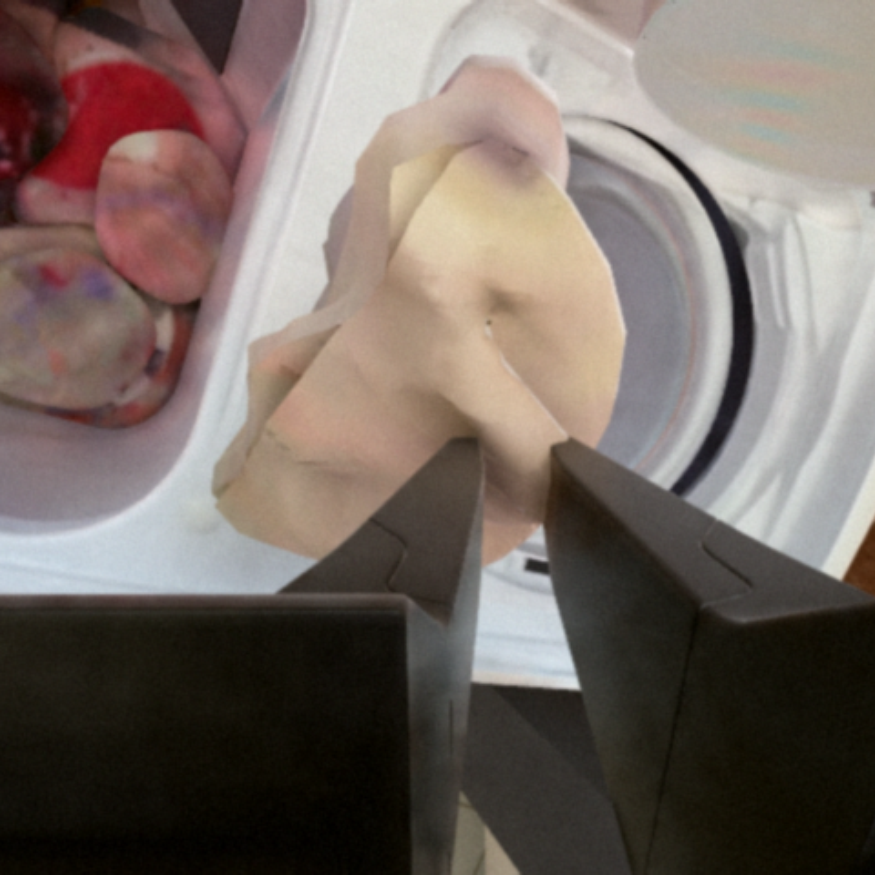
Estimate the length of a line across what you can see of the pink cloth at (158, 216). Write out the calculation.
True size ~ 11.7 cm
Edges: (140, 287), (181, 131)
Apparent size = sqrt((181 - 140)**2 + (287 - 131)**2) = 161 px
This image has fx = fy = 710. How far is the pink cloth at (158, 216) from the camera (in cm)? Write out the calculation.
Distance from the camera = focal length * true size / apparent size = 710 * 11.7 / 161 = 51.6 cm
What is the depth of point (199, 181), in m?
0.522
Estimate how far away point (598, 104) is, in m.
0.327
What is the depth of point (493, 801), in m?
0.603
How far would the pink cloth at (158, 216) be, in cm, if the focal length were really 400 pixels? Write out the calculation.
Distance from the camera = focal length * true size / apparent size = 400 * 11.7 / 161 = 29.1 cm
